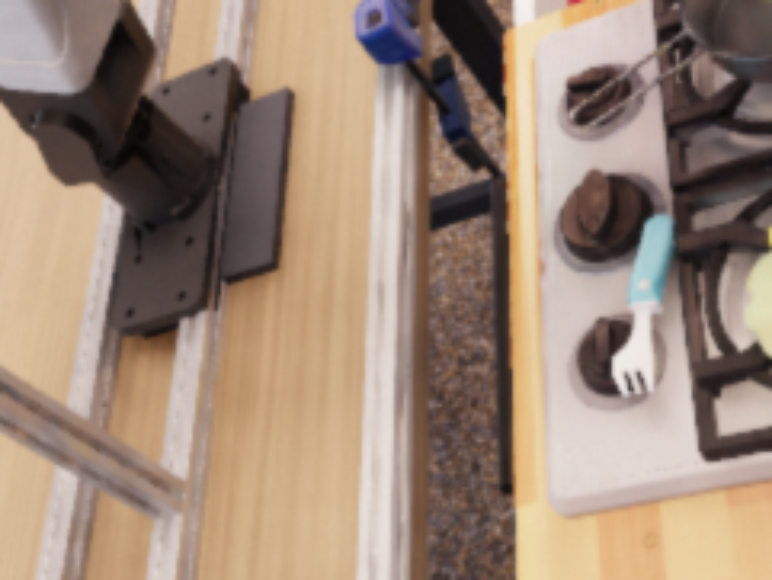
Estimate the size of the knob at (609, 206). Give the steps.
Physical span ≈ 4.7 cm
Endpoints: (583, 260), (625, 176)
Apparent span = √((625 - 583)² + (260 - 176)²) = 94 px
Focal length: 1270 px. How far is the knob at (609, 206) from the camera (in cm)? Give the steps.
Distance from the camera = focal length × physical span / apparent span = 1270 × 4.7 / 94 = 63.5 cm
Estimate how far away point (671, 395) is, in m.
0.566
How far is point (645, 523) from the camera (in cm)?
55.6
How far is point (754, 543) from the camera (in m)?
0.526
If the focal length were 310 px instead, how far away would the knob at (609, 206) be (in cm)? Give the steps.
Distance from the camera = focal length × physical span / apparent span = 310 × 4.7 / 94 = 15.5 cm
